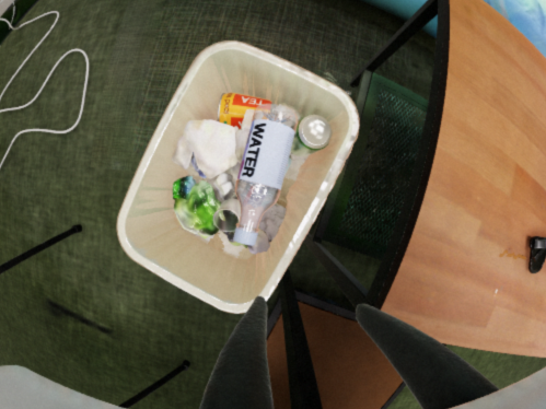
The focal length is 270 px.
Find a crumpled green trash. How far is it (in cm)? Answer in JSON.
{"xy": [204, 206], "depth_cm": 41.4}
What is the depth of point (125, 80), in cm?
68.0
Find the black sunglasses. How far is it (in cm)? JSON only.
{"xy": [535, 265], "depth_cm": 20.0}
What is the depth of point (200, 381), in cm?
77.6
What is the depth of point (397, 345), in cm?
8.9
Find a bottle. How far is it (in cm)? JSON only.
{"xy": [255, 189], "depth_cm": 34.9}
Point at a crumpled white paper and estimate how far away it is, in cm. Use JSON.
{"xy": [199, 138], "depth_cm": 35.6}
